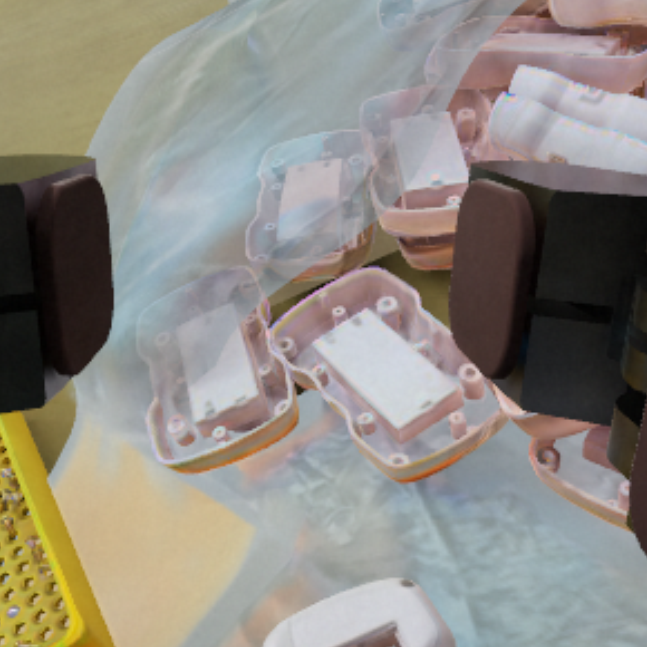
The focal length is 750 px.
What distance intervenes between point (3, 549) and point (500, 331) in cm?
20.2

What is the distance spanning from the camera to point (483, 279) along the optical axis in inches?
4.99

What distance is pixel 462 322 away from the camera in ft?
0.449

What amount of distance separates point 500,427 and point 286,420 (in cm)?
7.0

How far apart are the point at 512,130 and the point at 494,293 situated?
0.613 ft

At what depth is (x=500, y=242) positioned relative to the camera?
0.391 feet

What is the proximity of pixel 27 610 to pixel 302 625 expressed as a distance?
9.2 centimetres

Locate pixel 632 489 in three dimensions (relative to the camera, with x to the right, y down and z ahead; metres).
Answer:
(0.033, 0.018, 0.081)

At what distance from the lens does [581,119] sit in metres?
0.279

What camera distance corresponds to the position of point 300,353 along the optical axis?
11.56 inches

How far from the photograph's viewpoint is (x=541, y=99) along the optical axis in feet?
0.954

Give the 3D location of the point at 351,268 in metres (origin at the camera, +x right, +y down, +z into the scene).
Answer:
(0.011, -0.022, 0.315)

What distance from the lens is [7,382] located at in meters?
0.108

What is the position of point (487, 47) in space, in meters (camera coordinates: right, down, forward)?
(0.070, -0.117, 0.343)

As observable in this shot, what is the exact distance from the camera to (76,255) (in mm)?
118

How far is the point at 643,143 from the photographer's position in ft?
0.819

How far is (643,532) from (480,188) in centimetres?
6.7
